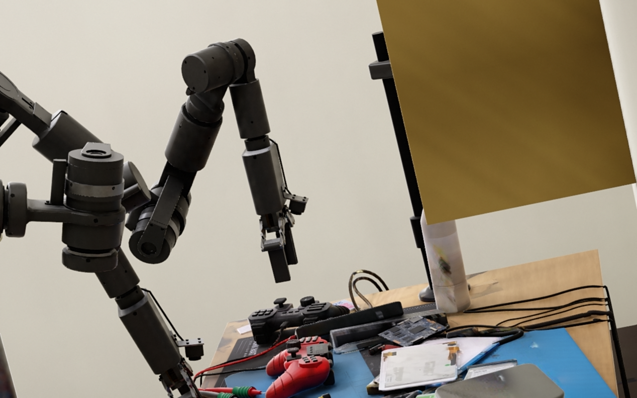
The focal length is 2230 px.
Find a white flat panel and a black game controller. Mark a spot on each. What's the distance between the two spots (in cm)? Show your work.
White flat panel: pixel (430, 371), depth ≈ 311.9 cm
Black game controller: pixel (261, 324), depth ≈ 350.3 cm
Gap in the image plane ≈ 25.0 cm
Depth gap = 350.3 - 311.9 = 38.4 cm
Straight-line distance = √(gap in the image plane² + depth gap²) = √(25.0² + 38.4²) = 45.8 cm
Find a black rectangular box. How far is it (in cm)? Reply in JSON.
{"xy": [374, 314], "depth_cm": 339.8}
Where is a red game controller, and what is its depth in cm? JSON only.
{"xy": [296, 378], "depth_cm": 317.9}
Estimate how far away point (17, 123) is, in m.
3.332
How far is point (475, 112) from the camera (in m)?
2.286
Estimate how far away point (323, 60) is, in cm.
525.6
